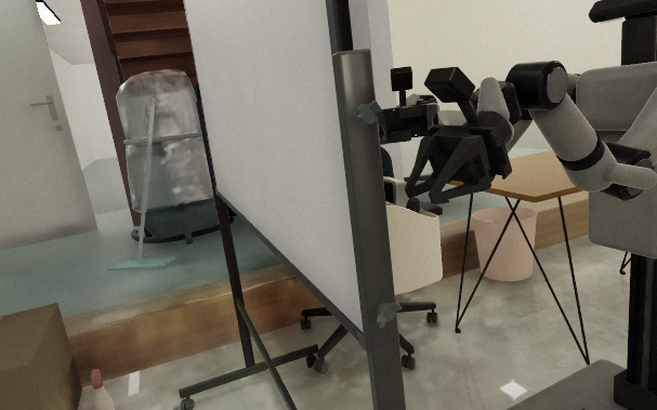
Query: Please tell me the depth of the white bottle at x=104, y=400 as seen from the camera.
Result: 163.9 cm
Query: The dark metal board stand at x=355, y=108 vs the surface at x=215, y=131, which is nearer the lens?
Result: The dark metal board stand at x=355, y=108
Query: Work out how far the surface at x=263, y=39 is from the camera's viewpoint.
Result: 67.1 cm
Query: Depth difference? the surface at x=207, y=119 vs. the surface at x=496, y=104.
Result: 92.0 cm
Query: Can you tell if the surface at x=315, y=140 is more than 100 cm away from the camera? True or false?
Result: False
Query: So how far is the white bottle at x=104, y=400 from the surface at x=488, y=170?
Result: 169.4 cm
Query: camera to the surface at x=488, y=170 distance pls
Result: 52.2 cm
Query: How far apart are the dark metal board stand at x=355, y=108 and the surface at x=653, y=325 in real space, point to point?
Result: 112.4 cm
